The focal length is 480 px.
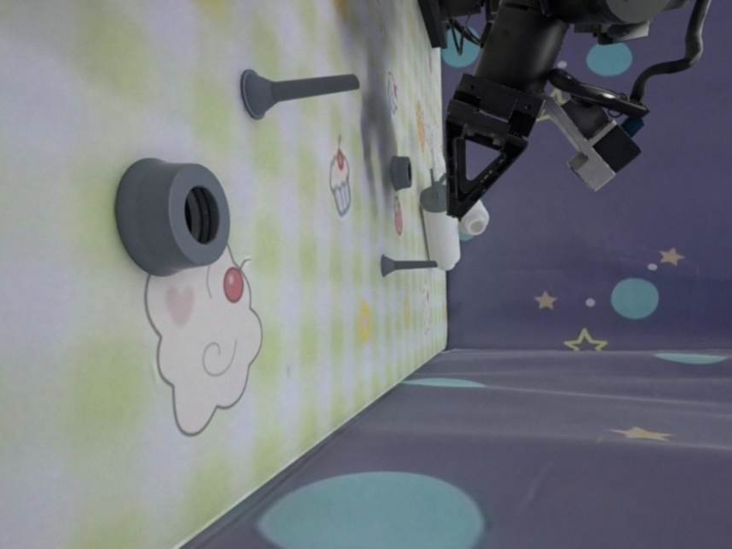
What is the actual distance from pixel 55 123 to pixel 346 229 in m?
0.221

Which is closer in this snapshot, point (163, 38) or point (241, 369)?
point (163, 38)

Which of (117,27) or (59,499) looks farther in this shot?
(117,27)

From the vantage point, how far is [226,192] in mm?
188

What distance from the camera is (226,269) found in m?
0.187

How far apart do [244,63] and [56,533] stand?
17.5 cm

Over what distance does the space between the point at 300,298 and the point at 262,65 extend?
112 mm

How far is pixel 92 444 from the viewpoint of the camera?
0.409 ft

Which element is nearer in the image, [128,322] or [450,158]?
[128,322]

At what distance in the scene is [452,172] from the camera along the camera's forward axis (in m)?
0.377

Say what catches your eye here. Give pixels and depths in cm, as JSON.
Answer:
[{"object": "grey coupler ring", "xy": [149, 210], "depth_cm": 13.3}, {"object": "white cylinder", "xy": [433, 200], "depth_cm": 62.4}]

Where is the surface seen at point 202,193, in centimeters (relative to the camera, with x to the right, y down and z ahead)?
(-5.3, -2.6, 15.8)

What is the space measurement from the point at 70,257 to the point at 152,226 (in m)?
0.021

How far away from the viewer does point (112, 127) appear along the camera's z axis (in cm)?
13.4

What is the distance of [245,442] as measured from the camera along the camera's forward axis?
19.5 cm

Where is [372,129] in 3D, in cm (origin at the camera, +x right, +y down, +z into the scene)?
(0.6, -12.3, 40.8)

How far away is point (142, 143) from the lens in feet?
0.477

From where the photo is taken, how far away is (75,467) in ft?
0.393
